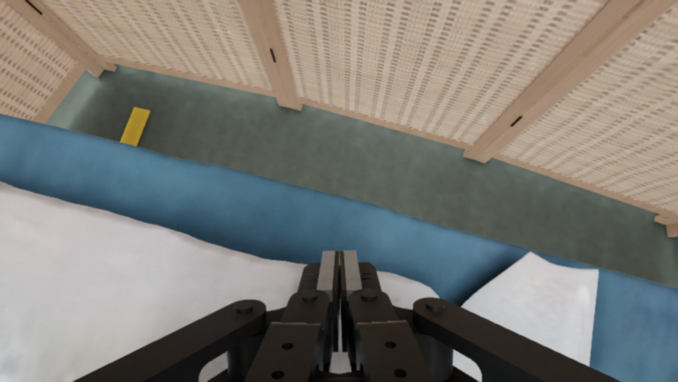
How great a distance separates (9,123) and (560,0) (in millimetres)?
554

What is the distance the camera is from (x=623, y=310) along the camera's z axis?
193 millimetres

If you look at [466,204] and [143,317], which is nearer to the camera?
[143,317]

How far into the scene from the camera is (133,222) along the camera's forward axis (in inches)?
6.84

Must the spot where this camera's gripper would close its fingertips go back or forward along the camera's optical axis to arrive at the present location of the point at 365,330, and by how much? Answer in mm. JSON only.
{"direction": "back", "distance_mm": 64}

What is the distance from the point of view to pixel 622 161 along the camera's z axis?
75.2 centimetres

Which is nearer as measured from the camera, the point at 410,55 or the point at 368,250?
the point at 368,250

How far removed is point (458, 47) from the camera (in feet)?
1.959

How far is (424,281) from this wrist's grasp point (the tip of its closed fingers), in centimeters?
6.5

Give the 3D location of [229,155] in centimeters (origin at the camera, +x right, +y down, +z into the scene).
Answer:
(-29.1, -9.5, 100.5)

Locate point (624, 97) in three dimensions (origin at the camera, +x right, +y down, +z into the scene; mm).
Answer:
(439, -143, 584)

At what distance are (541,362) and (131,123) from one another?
114.5 centimetres

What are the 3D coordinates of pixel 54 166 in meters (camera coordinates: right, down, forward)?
(-0.161, -0.014, 0.215)

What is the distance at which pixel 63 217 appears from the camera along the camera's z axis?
6.73 inches

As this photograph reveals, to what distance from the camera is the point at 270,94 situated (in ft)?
3.201

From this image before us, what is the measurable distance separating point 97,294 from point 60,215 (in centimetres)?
4.3

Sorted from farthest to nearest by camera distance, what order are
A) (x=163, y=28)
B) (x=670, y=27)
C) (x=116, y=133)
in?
(x=116, y=133)
(x=163, y=28)
(x=670, y=27)

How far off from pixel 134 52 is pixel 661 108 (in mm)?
1073

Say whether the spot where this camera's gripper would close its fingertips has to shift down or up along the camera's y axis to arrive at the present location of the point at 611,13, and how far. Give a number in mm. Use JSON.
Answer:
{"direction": "up", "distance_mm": 247}

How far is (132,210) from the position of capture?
20.9 centimetres

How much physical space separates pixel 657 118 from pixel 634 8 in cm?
25.0

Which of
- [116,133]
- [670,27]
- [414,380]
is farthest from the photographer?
[116,133]

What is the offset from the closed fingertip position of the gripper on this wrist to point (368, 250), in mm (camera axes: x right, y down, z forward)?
(15, -4, 51)

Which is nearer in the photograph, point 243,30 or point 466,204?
point 243,30

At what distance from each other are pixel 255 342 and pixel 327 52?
0.690 m

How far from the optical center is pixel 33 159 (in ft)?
0.709

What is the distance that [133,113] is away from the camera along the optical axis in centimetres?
103.5
